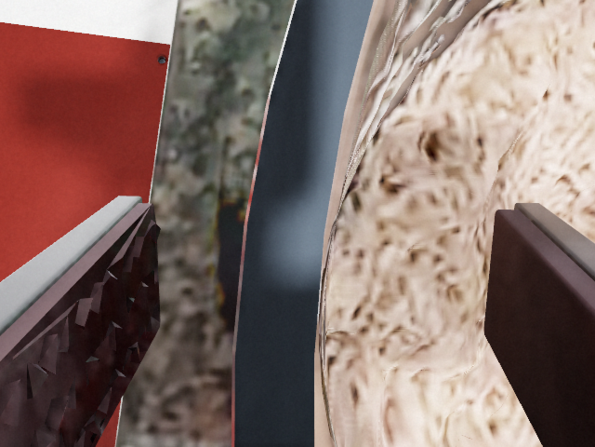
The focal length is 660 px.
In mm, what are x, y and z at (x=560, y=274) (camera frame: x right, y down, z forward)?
(27, 5, 68)

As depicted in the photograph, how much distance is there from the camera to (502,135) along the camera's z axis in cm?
14.8

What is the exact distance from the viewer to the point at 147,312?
0.090 metres

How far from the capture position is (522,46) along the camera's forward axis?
0.151 m

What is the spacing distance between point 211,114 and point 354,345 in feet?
0.329

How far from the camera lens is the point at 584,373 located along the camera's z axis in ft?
0.200

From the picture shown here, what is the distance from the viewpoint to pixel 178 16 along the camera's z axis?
0.699 feet

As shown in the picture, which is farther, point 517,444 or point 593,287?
point 517,444

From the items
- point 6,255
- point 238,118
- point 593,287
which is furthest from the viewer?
point 6,255

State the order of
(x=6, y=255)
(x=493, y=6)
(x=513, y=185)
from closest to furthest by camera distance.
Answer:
(x=493, y=6) → (x=513, y=185) → (x=6, y=255)

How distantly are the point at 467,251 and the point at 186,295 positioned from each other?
95 millimetres

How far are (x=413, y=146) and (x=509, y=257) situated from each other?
0.072 meters

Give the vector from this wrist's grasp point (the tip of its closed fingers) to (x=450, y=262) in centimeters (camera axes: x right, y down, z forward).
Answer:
(2.9, 0.2, 4.7)

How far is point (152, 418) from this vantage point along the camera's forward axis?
0.200m

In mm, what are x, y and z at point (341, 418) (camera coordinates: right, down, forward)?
(9, 38, 130)

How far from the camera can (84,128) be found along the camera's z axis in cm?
73.4

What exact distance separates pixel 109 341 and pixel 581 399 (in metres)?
0.049

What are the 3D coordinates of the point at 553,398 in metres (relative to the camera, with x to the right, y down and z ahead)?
(0.027, 0.018, 0.069)

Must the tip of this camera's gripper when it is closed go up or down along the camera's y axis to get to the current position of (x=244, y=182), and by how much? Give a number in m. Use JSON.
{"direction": "up", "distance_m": 0.020}

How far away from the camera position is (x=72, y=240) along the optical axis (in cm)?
7.5

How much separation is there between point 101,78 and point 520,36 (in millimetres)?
662

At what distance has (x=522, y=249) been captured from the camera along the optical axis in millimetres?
80

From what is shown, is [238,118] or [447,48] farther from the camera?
[238,118]

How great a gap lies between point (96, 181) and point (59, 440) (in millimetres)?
702

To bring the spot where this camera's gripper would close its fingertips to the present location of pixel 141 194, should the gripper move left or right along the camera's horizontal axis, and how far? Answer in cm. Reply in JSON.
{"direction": "left", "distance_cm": 17.7}

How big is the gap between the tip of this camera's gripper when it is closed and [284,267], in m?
0.054

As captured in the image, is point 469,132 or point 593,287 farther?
point 469,132
